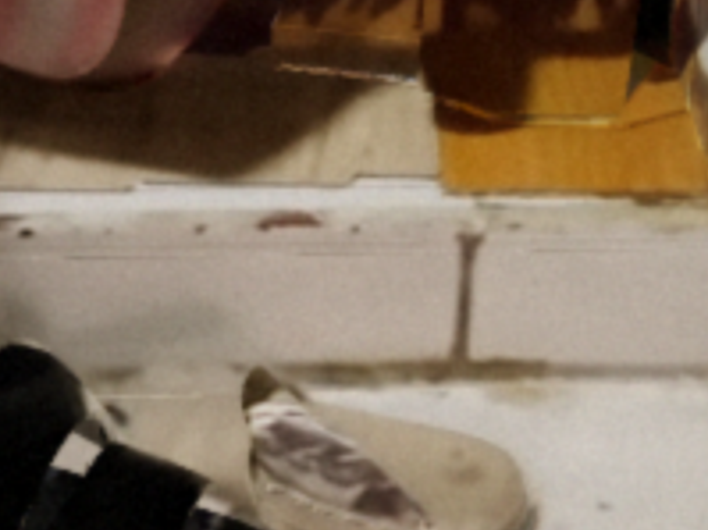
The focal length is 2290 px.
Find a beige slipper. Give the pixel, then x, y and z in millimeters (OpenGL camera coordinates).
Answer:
(428, 485), at (36, -108, -1116)

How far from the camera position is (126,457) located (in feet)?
3.49

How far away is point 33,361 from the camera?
1054 millimetres

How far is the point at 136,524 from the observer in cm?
103.2

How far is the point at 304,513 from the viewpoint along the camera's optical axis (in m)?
1.10

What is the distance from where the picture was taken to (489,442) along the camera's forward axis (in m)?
1.14

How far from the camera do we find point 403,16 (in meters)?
1.26

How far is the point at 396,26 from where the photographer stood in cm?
124.7

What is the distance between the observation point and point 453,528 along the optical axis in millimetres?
1092

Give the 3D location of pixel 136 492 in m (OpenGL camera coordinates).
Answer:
(-0.098, -0.103, -1.044)

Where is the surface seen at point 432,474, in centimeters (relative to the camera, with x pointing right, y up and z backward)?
(3.8, -10.3, -112.3)
